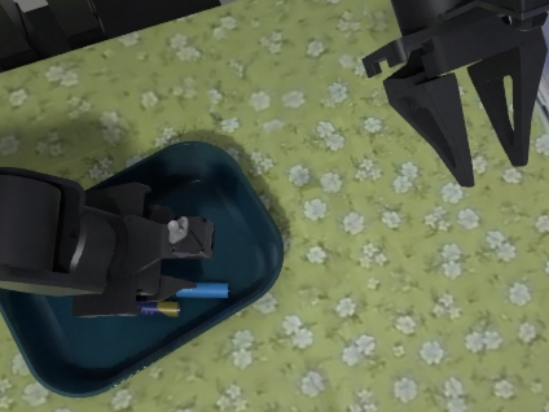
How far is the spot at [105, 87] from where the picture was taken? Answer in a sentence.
The image puts the spot at [105, 87] at a depth of 25.9 in.
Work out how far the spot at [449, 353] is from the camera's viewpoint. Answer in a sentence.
From the lens, the spot at [449, 353] is about 22.9 in away.
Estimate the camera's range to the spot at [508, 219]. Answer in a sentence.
The spot at [508, 219] sits 24.4 in from the camera.
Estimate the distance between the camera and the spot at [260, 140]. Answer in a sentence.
From the viewpoint of this photo, the spot at [260, 140] is 25.3 in away.
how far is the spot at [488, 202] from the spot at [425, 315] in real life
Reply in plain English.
Straight-line distance, the spot at [425, 315] to the spot at [488, 202]: 5.4 in.
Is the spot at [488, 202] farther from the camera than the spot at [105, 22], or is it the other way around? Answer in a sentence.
Depth comparison of the spot at [488, 202] and the spot at [105, 22]: the farther is the spot at [105, 22].
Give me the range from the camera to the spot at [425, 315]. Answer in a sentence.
The spot at [425, 315] is at a depth of 23.3 in.
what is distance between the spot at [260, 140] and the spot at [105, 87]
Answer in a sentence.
The actual distance between the spot at [260, 140] and the spot at [105, 87] is close to 6.9 in.
